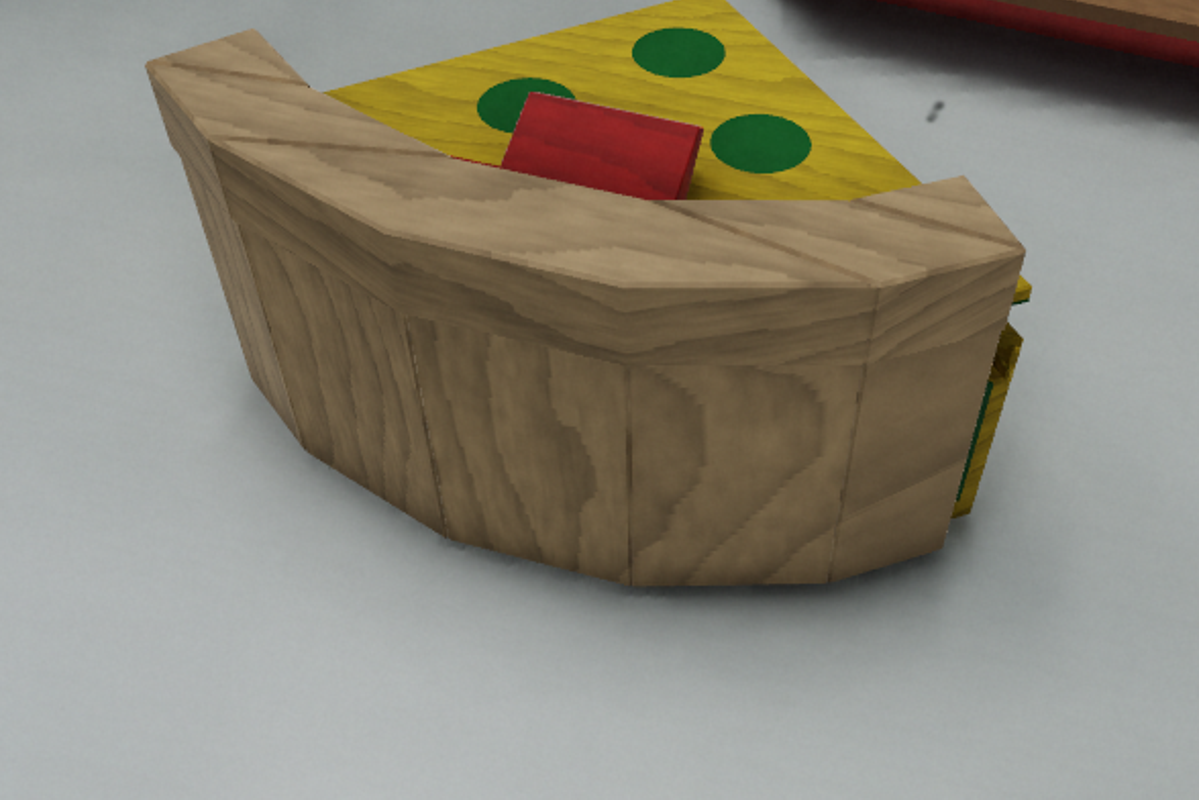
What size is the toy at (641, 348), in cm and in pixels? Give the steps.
Actual span ≈ 8.7 cm
Opposite edges: (214, 260), (976, 418)
Apparent span = √((976 − 214)² + (418 − 260)²) = 778 px
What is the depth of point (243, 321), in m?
0.17
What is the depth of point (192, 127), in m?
0.14
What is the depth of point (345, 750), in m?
0.15
